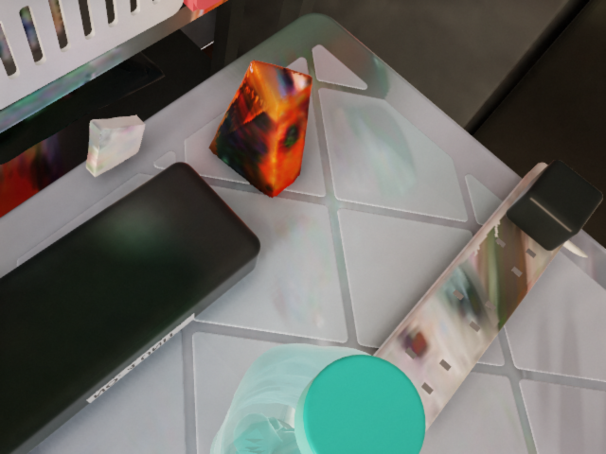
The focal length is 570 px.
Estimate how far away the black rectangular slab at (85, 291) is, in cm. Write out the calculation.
Physical size: about 8.8 cm
Endpoints: (48, 245), (142, 361)
Size in the image = sqrt((142 - 48)^2 + (361 - 245)^2) = 149 px
Distance from the camera = focal length * physical size / size in the image = 570 * 8.8 / 149 = 33.7 cm
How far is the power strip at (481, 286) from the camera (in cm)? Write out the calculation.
Physical size: about 5.3 cm
Endpoints: (450, 263), (514, 311)
Size in the image = sqrt((514 - 450)^2 + (311 - 263)^2) = 80 px
Distance from the camera = focal length * physical size / size in the image = 570 * 5.3 / 80 = 37.8 cm
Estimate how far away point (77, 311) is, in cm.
32.4
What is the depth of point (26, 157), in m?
0.91
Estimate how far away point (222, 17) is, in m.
0.91
